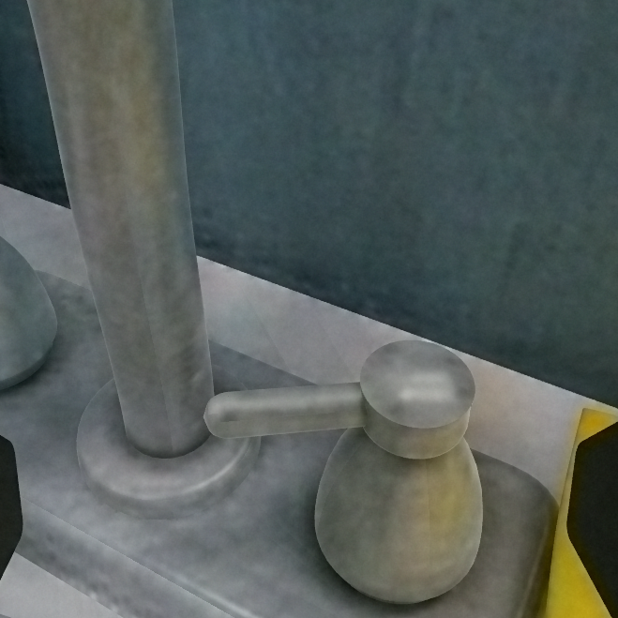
Input: Measure how far the tap handle at column 379, row 531 and the surface at column 575, row 377 are from each other. Report lengths in m. A rough figure will do.
Output: 0.09 metres.
Input: depth from camera for the spout at column 119, row 92
Report lengths in m. A rough figure will do.
Output: 0.10 metres.
Input: Give me the depth of the tap handle at column 379, row 531. Report lengths in m. A rough figure will do.
Output: 0.13 metres.
Input: Range to the surface at column 247, row 568? Report lengths in m. A rough figure will do.
Output: 0.15 metres.
Input: The spout at column 119, row 92 from the surface at column 46, row 174, distance? Report lengths in m. A rough figure will do.
Output: 0.16 metres.
